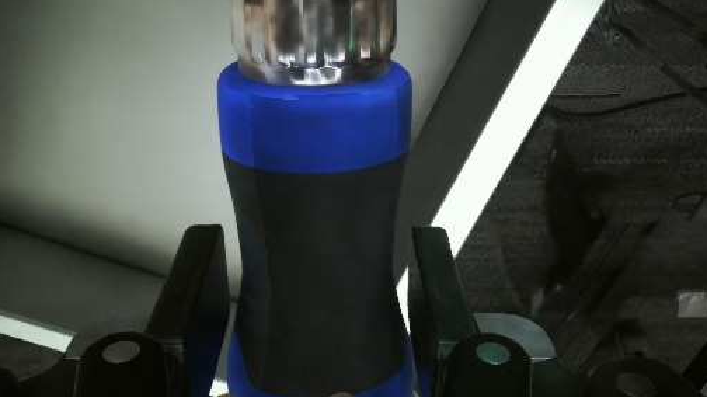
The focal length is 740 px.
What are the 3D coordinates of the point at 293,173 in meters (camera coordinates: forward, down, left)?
(0.121, -0.004, 0.010)

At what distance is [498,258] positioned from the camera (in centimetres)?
118.1

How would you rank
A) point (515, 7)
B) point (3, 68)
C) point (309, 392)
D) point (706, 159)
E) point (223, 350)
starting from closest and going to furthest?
point (309, 392) → point (515, 7) → point (3, 68) → point (223, 350) → point (706, 159)

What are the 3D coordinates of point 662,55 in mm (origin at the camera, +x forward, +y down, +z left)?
(1027, -200, -432)

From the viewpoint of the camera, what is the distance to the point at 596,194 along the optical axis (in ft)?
3.705

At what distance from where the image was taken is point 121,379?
0.100 meters

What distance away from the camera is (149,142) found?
1.123 ft

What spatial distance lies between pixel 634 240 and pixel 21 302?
1035 mm

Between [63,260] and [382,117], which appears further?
[63,260]

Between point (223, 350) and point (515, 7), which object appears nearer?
point (515, 7)

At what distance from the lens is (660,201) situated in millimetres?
1138

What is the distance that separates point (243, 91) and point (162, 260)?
0.271m

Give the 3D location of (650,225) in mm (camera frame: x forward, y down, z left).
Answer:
(1158, 42, -468)

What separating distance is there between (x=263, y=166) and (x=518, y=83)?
0.517ft

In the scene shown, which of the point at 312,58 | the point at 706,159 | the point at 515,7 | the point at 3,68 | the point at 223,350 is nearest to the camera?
the point at 312,58

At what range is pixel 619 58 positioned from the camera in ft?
3.369

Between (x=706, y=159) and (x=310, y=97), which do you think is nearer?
(x=310, y=97)

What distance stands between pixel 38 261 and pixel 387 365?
26.0 centimetres

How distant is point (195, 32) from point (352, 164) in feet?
0.717

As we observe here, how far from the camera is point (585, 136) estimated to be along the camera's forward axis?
1083 mm

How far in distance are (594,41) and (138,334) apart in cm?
49.6

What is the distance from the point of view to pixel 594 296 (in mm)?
1221

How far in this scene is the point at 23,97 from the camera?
330mm
